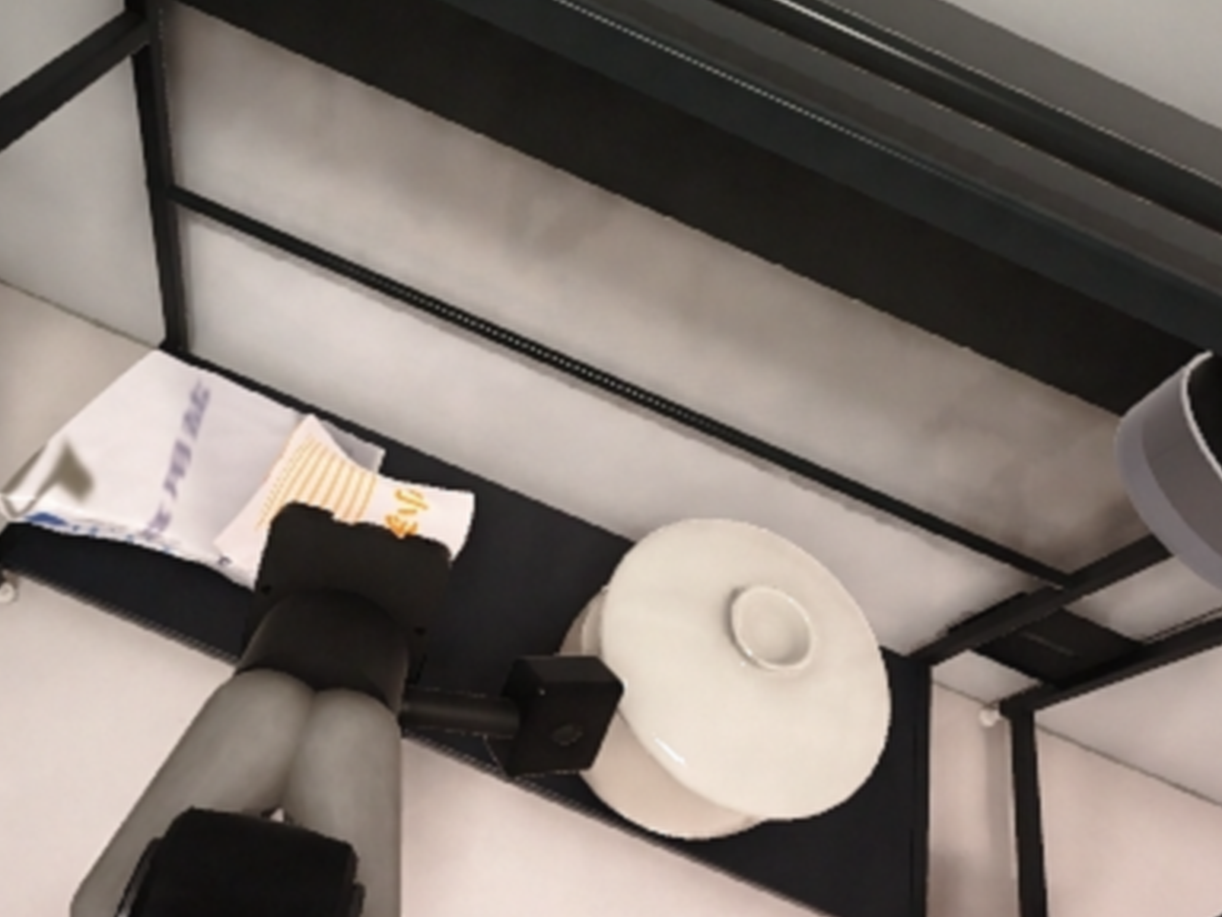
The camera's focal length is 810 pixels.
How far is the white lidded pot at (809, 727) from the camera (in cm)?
33.7
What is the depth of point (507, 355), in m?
0.420
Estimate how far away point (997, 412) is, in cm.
35.3
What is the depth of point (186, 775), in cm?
22.3
